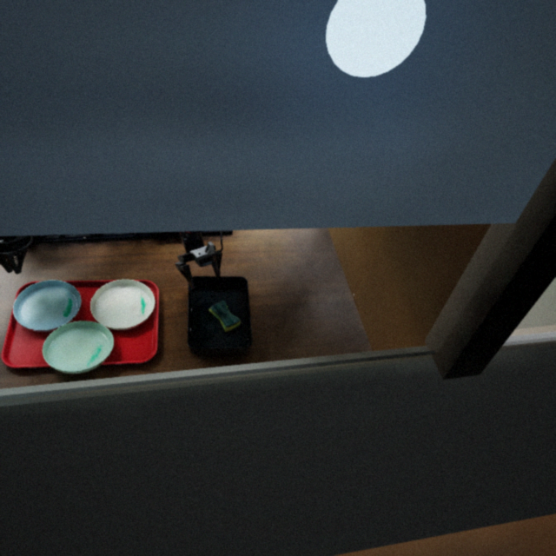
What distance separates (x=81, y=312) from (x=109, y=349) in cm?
17.3

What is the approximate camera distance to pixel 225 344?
154.9cm

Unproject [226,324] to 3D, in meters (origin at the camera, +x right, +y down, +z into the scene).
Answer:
(-0.151, 0.136, 1.567)

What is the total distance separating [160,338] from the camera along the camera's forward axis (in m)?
1.55

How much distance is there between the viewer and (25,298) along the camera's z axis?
5.164ft

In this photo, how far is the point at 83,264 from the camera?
1.70m

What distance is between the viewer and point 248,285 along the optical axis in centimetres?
165.9

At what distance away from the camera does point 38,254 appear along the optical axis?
1.70 meters

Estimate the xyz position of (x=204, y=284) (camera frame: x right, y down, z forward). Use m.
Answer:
(-0.230, 0.020, 1.678)

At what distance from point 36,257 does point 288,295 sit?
2.642 feet

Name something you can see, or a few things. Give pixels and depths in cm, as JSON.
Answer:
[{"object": "white plate", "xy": [112, 303], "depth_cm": 160.0}, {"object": "black tray", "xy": [214, 341], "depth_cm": 155.0}, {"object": "light blue plate", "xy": [57, 298], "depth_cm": 158.9}]

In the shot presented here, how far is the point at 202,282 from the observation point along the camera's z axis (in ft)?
5.49

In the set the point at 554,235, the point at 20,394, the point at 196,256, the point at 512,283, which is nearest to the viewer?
the point at 554,235

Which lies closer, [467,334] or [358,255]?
[467,334]

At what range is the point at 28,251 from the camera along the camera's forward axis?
1702 millimetres

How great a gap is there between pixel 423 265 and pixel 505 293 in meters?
0.37

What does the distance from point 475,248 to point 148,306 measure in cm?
97.1

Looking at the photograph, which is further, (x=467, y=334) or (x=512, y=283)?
(x=467, y=334)
